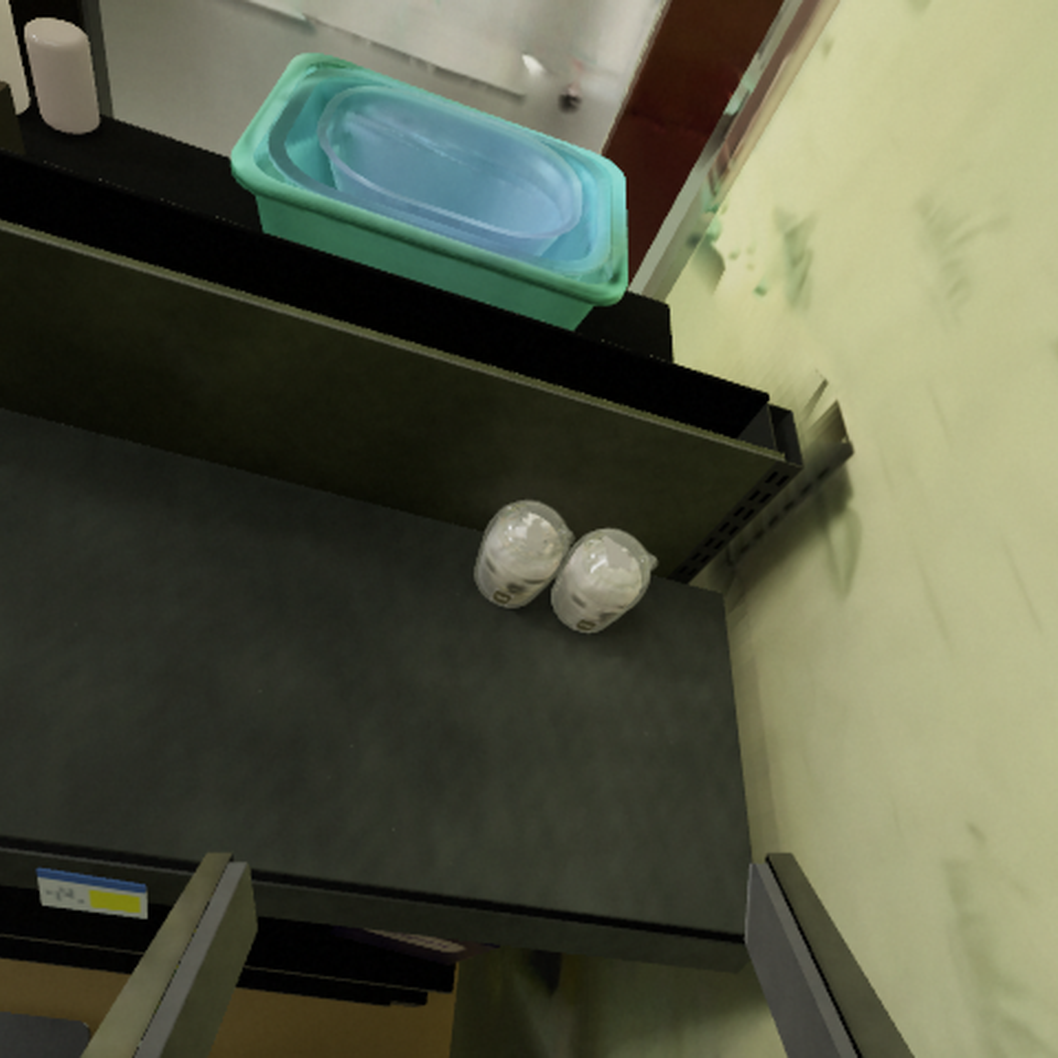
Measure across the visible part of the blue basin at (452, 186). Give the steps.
Real size ≈ 26.5 cm
Edge pixels: (317, 121), (581, 209)
Size in the image = √((581 - 317)² + (209 - 121)²) = 278 px
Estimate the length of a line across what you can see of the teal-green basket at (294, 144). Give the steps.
Real size ≈ 33.2 cm
Edge pixels: (282, 113), (610, 222)
Size in the image = √((610 - 282)² + (222 - 113)²) = 346 px
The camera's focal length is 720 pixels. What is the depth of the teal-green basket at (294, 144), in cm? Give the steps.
Distance from the camera = focal length · real size / size in the image = 720 · 33.2 / 346 = 69.1 cm
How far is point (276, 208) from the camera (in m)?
0.639
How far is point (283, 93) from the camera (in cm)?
69.9
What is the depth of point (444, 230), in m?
0.645
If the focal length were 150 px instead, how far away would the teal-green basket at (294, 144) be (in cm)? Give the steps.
Distance from the camera = focal length · real size / size in the image = 150 · 33.2 / 346 = 14.4 cm
